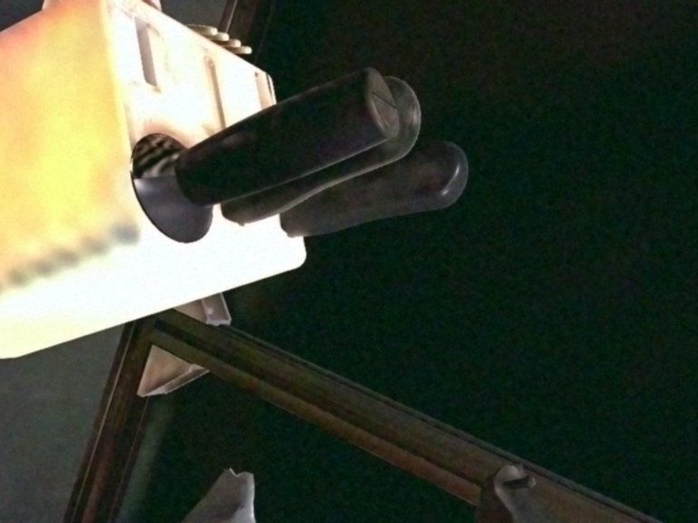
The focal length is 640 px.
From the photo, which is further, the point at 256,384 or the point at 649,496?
the point at 256,384

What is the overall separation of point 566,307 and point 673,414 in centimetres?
5.6

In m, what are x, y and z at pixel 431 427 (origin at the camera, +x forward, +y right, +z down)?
(0.259, 0.033, 0.067)

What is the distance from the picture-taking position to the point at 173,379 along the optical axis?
0.316m

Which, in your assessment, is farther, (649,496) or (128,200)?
(649,496)

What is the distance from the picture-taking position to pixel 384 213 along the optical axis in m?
0.179

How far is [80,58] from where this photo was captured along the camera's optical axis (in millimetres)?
147

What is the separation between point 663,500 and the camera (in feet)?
0.790

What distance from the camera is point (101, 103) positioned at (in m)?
0.144

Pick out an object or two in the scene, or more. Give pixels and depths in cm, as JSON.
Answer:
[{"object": "toy sharpening steel", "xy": [318, 118], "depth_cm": 12.2}]

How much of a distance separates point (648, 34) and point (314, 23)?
160mm

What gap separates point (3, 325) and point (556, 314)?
202 mm

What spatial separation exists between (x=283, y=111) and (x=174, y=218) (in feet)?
0.114

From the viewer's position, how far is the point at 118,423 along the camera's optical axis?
0.326m

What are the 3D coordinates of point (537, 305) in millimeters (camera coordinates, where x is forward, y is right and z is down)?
(267, 79, 19)

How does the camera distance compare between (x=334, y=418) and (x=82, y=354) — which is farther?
(x=82, y=354)

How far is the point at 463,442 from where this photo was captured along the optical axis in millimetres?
251

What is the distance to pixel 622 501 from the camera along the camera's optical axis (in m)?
0.247
